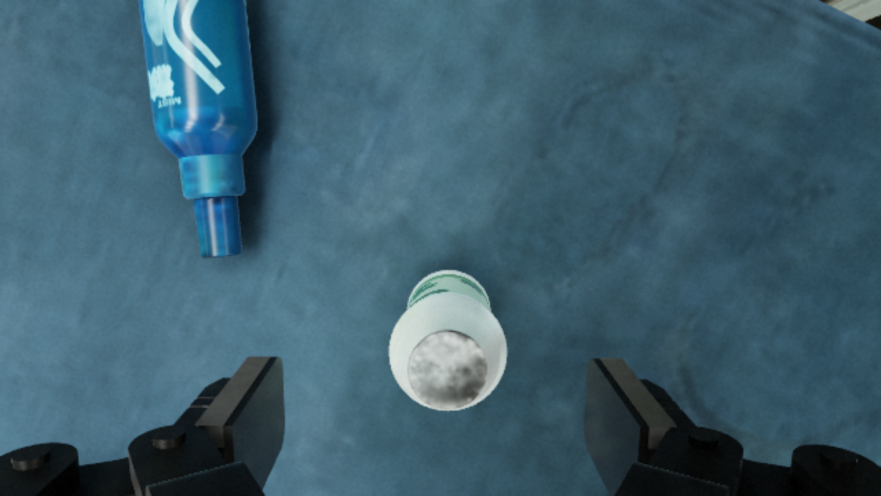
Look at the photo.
The blue spray bottle at <215, 73> lies roughly 17.1 centimeters from the fingertips.
Lining the jaws up with the surface at <404, 79> requires a translation of 1.3 centimeters left and 8.0 centimeters up.
Distance from the fingertips to the surface at <753, 15>: 23.9 centimeters.
Relative to the jaws, the side-to-side position of the surface at <92, 128> is 15.4 centimeters left.
The gripper, to aim squarely at the surface at <92, 128>, must move in the image up.
